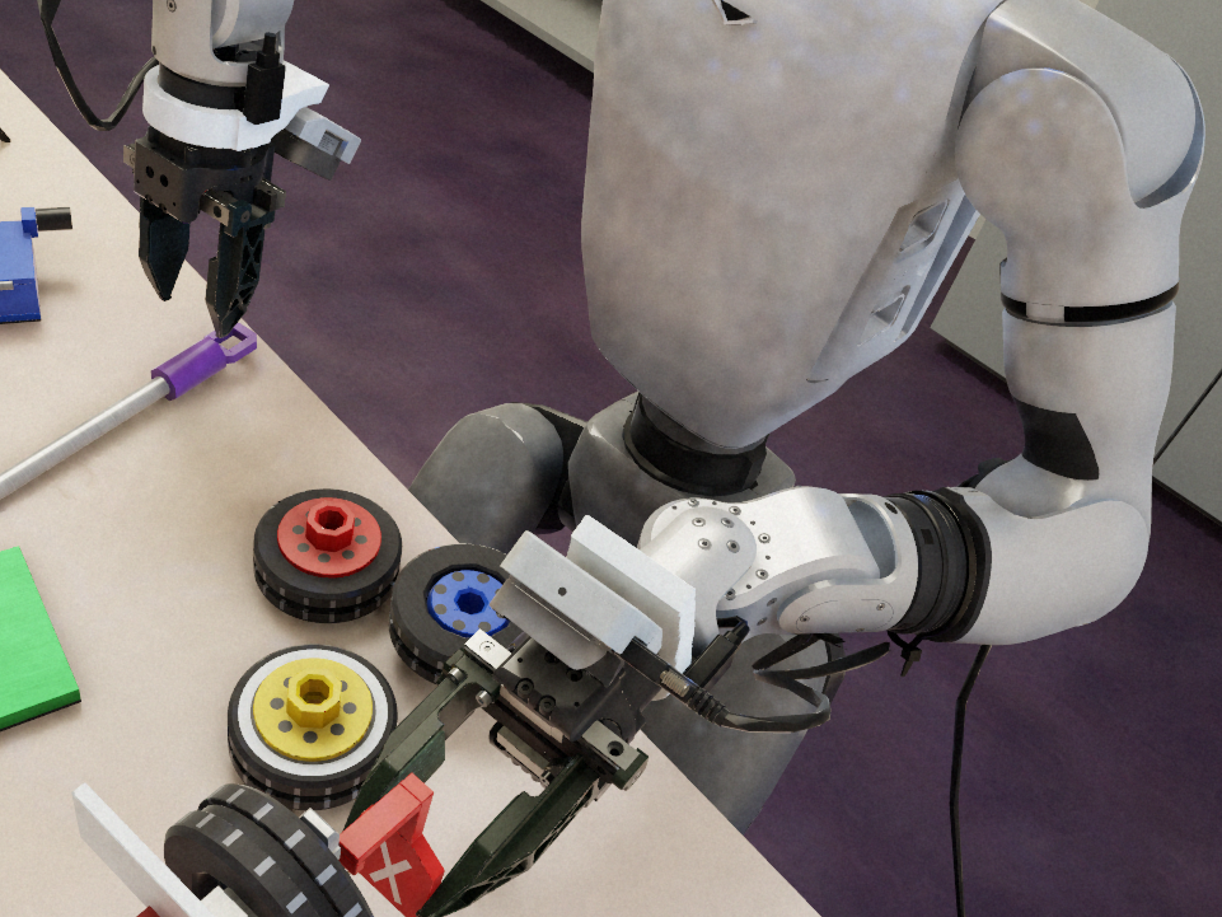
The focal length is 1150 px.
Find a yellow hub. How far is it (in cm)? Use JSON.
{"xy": [303, 702], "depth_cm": 47.4}
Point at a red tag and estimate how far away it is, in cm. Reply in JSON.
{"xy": [406, 878], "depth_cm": 38.8}
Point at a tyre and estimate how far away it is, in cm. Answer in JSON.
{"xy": [296, 780], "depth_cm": 46.6}
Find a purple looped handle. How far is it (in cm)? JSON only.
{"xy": [186, 368], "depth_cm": 63.9}
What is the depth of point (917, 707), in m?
1.575
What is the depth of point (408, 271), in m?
2.136
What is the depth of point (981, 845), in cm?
143.4
